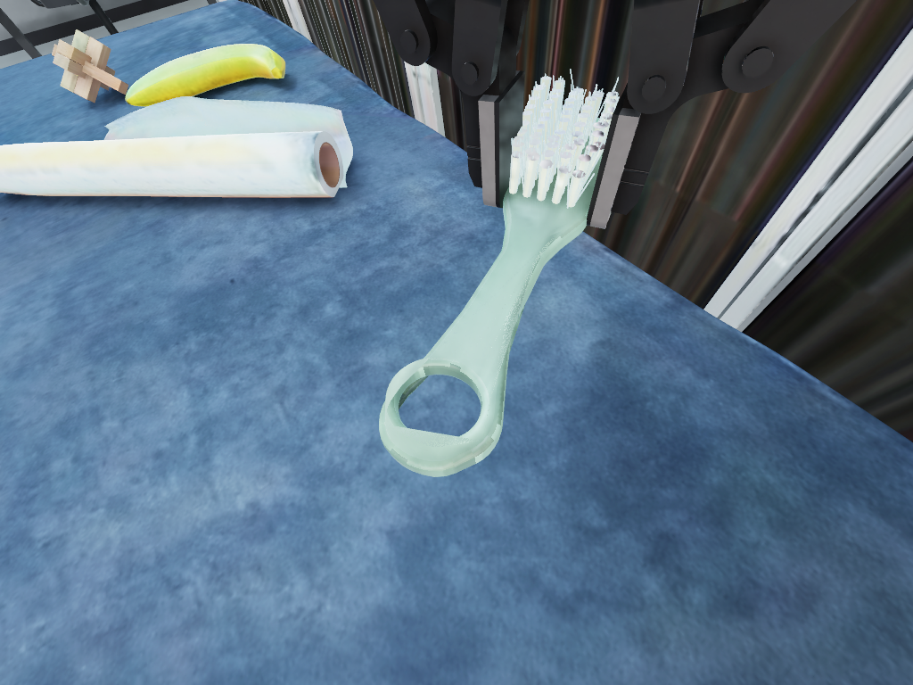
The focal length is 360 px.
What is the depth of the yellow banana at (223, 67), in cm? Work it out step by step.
True size ≈ 17.3 cm
Edge pixels: (130, 87), (280, 56)
Apparent size = √((280 - 130)² + (87 - 56)²) = 153 px
Distance = focal length · true size / apparent size = 360 · 17.3 / 153 = 40.7 cm
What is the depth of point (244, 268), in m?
0.268
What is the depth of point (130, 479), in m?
0.188
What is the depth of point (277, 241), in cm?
28.1
